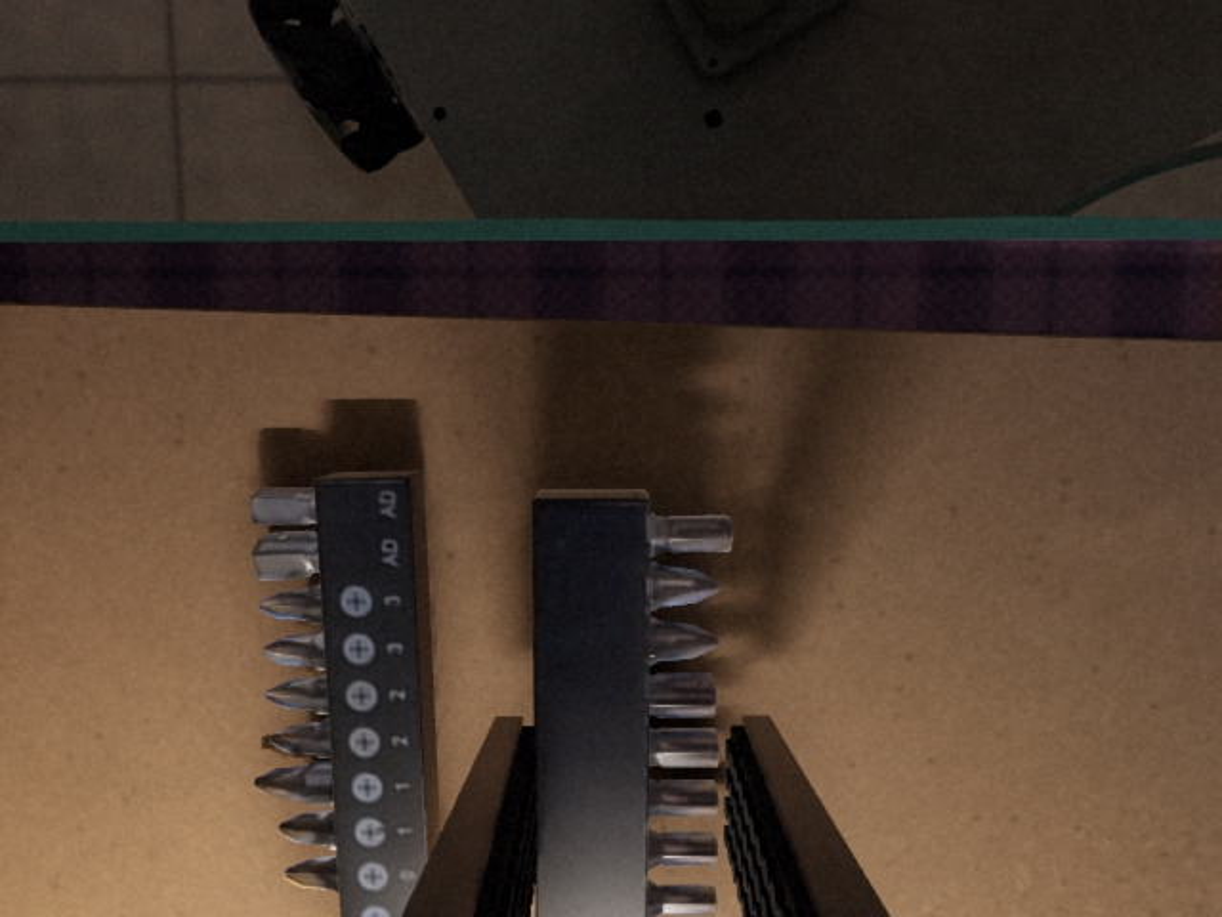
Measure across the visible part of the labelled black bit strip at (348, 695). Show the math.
True size ≈ 3.0 cm
Edges: (265, 699), (433, 691)
Size in the image = √((433 - 265)² + (699 - 691)²) = 168 px
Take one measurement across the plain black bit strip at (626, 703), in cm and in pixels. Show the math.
True size ≈ 2.7 cm
Edges: (533, 703), (716, 703)
Size in the image = 716 - 533 = 183 px
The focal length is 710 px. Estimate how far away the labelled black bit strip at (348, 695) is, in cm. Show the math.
Depth = focal length · true size / size in the image = 710 · 3.0 / 168 = 12.7 cm
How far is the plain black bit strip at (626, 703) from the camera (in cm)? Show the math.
Depth = focal length · true size / size in the image = 710 · 2.7 / 183 = 10.5 cm
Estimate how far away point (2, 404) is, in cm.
13.0
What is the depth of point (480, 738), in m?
0.136
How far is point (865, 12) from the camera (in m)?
0.497
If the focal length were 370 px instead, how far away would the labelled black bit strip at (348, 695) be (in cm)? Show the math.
Depth = focal length · true size / size in the image = 370 · 3.0 / 168 = 6.6 cm
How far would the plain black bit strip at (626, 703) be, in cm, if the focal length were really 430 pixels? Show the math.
Depth = focal length · true size / size in the image = 430 · 2.7 / 183 = 6.3 cm
